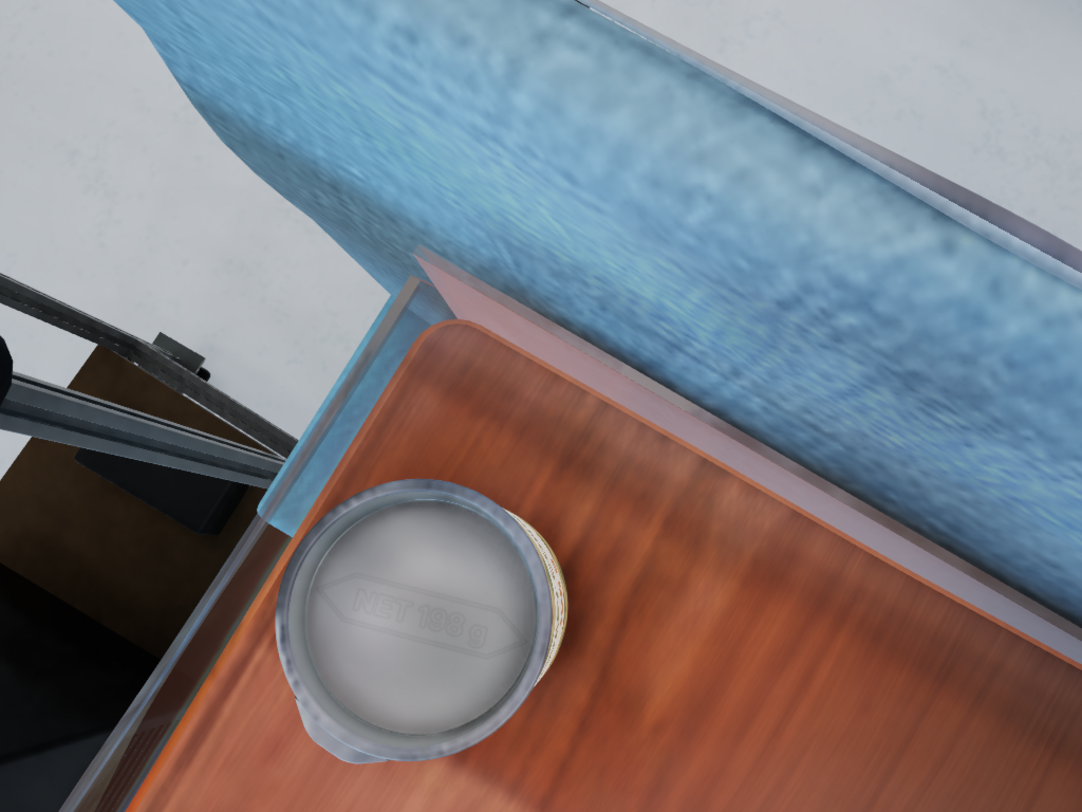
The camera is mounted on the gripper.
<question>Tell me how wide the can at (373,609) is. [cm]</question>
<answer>7.1 cm.</answer>
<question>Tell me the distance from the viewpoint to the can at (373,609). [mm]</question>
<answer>198 mm.</answer>
